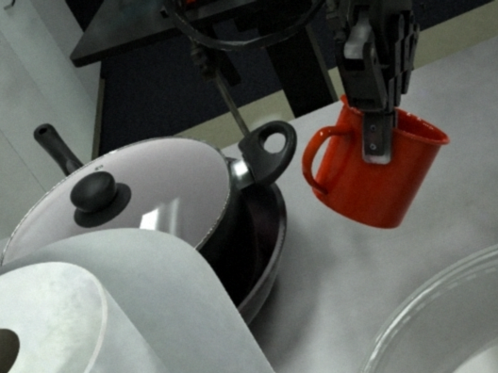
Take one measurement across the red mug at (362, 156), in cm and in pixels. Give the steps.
Physical size ≈ 9.3 cm
Edge pixels: (319, 130), (418, 189)
Size in the image = √((418 - 319)² + (189 - 130)²) = 115 px
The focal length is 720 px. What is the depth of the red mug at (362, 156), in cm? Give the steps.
Distance = focal length × physical size / size in the image = 720 × 9.3 / 115 = 58.2 cm
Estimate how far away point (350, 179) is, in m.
0.549
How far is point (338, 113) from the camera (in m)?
0.883
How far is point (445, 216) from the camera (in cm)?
68.3
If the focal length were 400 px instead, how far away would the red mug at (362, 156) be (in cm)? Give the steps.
Distance = focal length × physical size / size in the image = 400 × 9.3 / 115 = 32.3 cm
